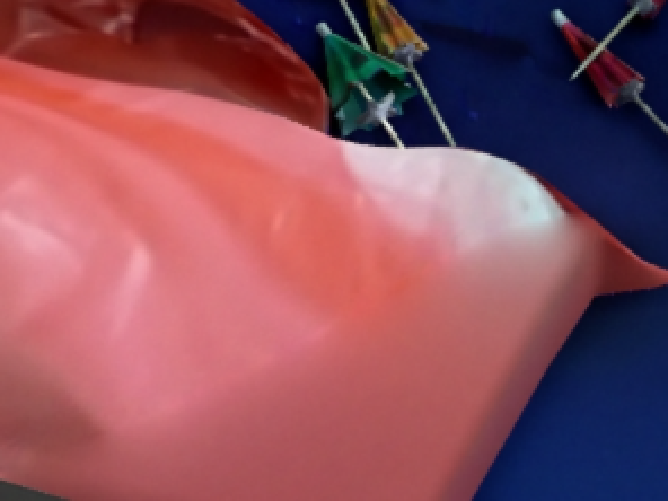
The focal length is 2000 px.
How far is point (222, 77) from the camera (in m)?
0.762
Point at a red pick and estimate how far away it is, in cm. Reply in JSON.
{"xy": [623, 86], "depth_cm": 80.1}
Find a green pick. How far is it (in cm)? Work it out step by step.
Pixel: (378, 84)
Opposite edges: (330, 91), (410, 76)
Apparent size = √((410 − 330)² + (91 − 76)²) = 81 px
Physical size ≈ 3.2 cm
Distance from the camera = focal length × physical size ÷ apparent size = 2000 × 3.2 ÷ 81 = 79.0 cm
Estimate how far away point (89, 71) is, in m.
0.746
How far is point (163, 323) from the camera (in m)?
0.672
